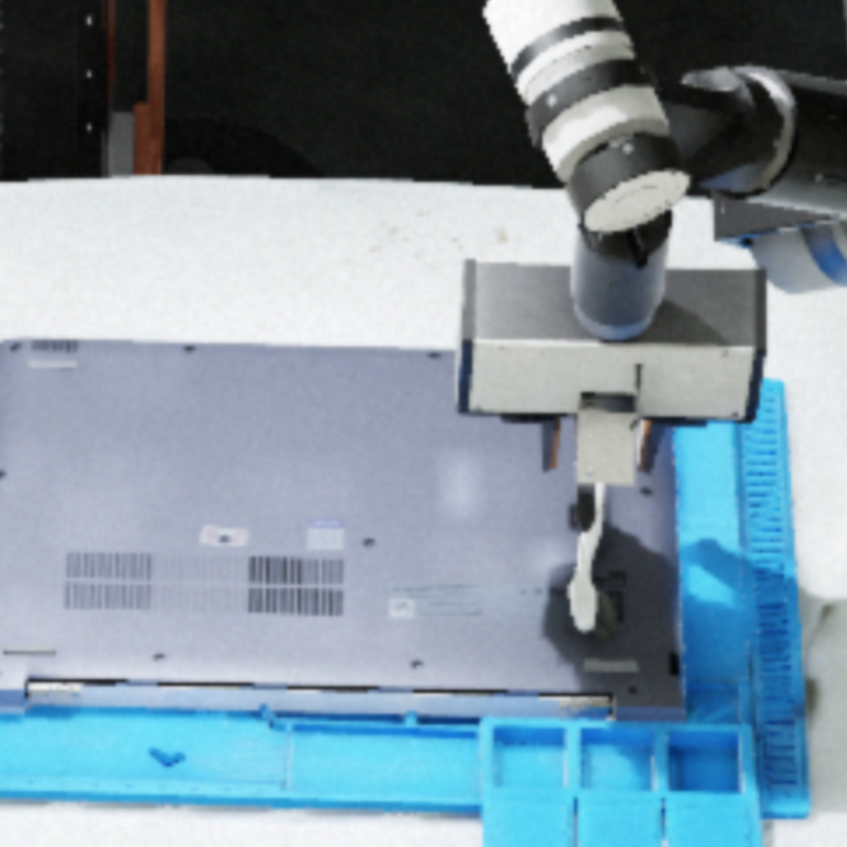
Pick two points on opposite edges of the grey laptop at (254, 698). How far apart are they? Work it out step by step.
Actual span ≈ 28.0 cm
Endpoints: (24, 696), (611, 703)
Span in the image = sqrt((611 - 24)^2 + (703 - 696)^2) = 587 px
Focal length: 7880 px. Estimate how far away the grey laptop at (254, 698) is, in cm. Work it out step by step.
Distance = focal length * actual span / span in the image = 7880 * 28.0 / 587 = 375.9 cm
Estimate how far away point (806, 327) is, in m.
3.983
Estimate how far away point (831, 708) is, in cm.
377.5
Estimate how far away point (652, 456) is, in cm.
380.3
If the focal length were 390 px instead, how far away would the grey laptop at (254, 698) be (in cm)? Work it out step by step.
Distance = focal length * actual span / span in the image = 390 * 28.0 / 587 = 18.6 cm
